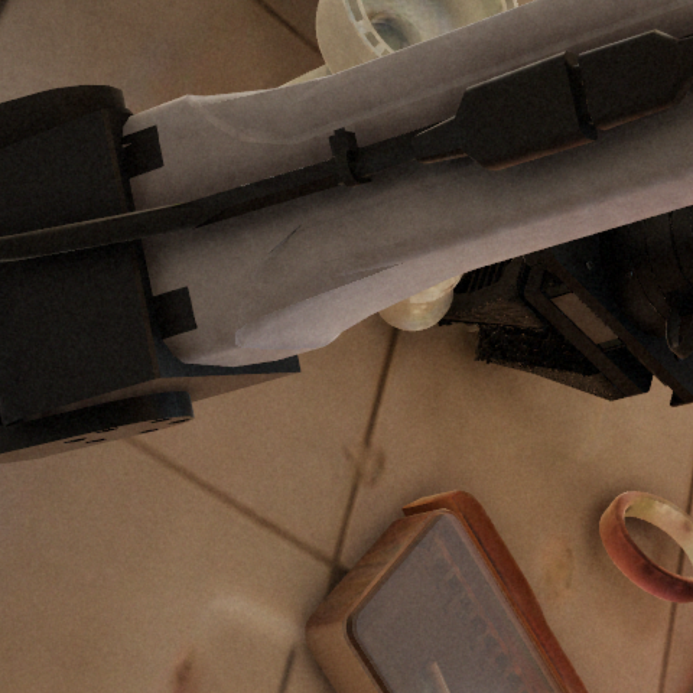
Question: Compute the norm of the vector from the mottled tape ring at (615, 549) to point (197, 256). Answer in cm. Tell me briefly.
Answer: Around 40.2 cm, point to point.

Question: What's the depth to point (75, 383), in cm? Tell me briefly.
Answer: Point (75, 383) sits about 42.2 cm away.

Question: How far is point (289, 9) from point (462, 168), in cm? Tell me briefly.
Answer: Just about 36.8 cm.

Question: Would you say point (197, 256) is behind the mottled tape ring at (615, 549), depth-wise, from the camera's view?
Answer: no

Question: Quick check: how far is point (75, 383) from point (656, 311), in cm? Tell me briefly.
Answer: Somewhere around 29.1 cm.

